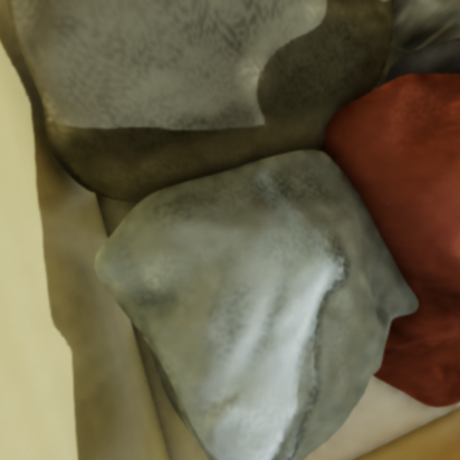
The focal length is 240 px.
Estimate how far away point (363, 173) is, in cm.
18.9
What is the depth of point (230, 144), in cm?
18.8
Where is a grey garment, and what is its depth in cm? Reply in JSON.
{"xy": [248, 278], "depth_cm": 12.8}
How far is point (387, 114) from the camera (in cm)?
16.6
